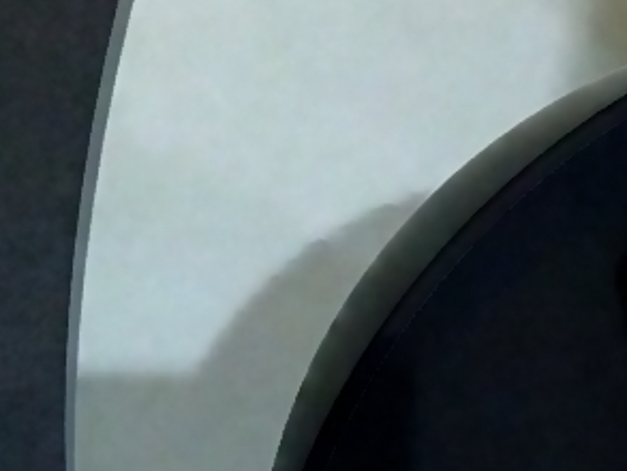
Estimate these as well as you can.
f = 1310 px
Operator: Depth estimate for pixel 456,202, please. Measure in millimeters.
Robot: 157
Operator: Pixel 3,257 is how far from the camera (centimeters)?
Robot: 107.1
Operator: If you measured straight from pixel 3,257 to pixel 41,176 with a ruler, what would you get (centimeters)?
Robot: 7.5
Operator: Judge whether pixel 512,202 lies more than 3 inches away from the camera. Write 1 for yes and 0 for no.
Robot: 1
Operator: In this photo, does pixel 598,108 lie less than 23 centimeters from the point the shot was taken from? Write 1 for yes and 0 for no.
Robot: 1
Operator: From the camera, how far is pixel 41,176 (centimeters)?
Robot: 106.0
